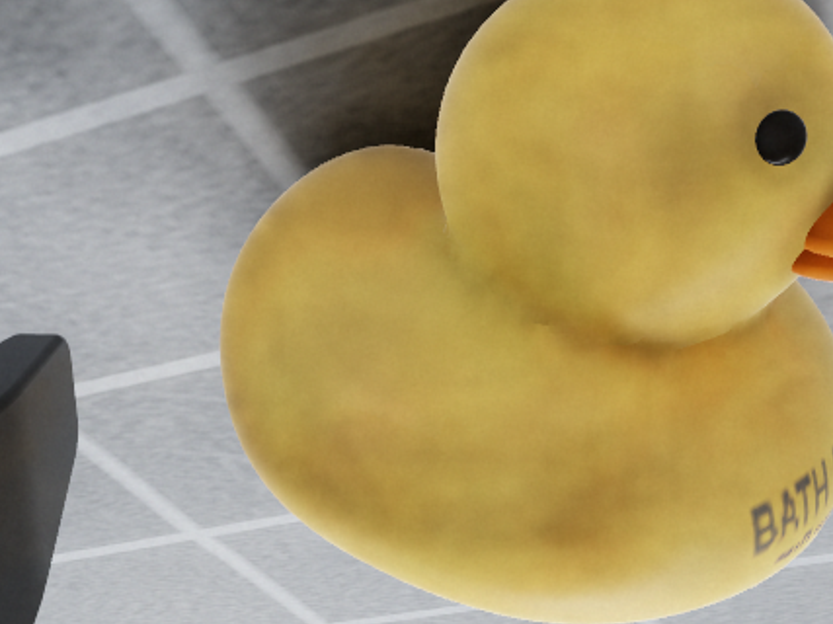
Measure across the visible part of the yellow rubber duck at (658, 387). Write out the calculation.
True size ≈ 3.6 cm
Edges: (437, 129), (799, 551)
Size in pixels = √((799 − 437)² + (551 − 129)²) = 556 px
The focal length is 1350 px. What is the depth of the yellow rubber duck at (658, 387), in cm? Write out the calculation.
Distance from the camera = focal length × true size / size in pixels = 1350 × 3.6 / 556 = 8.7 cm
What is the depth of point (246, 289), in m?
0.102
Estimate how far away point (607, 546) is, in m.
0.081
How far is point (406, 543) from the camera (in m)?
0.085
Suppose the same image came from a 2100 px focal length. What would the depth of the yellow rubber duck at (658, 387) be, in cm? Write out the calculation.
Distance from the camera = focal length × true size / size in pixels = 2100 × 3.6 / 556 = 13.6 cm
